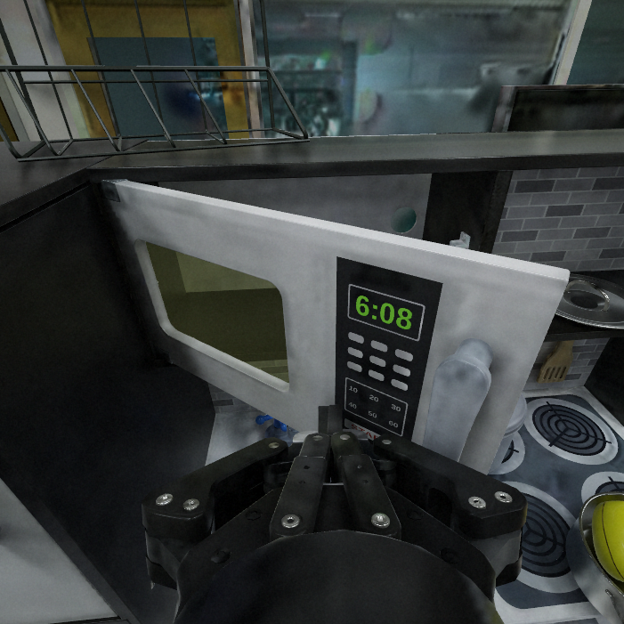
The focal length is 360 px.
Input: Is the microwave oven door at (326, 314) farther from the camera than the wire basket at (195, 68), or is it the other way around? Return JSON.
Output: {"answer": "wire basket"}
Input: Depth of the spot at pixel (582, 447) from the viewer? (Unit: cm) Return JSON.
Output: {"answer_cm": 47}
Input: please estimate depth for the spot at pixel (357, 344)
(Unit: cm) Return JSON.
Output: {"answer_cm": 18}
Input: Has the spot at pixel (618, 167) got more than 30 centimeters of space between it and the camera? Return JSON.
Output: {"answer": true}
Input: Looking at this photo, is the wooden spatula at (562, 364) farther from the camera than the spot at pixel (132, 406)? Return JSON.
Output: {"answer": true}
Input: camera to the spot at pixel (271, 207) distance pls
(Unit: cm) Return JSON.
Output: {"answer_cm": 39}
